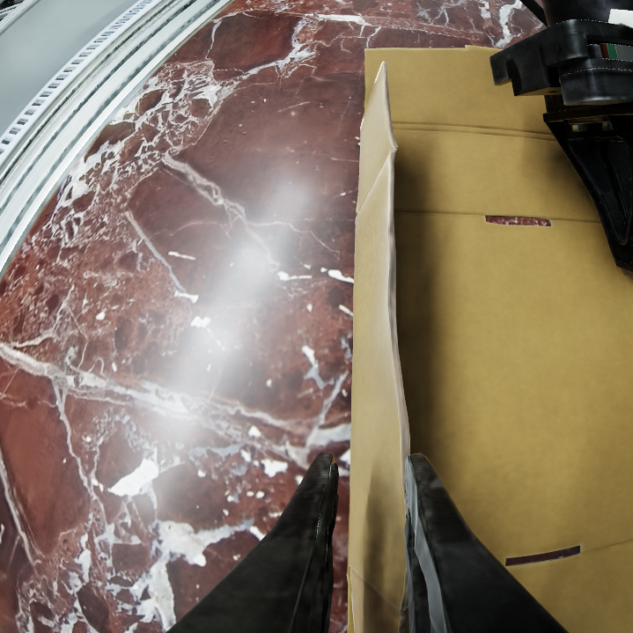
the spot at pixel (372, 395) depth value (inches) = 5.0
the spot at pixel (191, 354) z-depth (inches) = 6.4
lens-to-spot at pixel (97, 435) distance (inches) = 6.1
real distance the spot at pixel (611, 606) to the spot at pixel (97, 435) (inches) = 9.1
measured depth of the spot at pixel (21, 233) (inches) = 8.0
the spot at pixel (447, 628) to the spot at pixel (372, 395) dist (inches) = 3.4
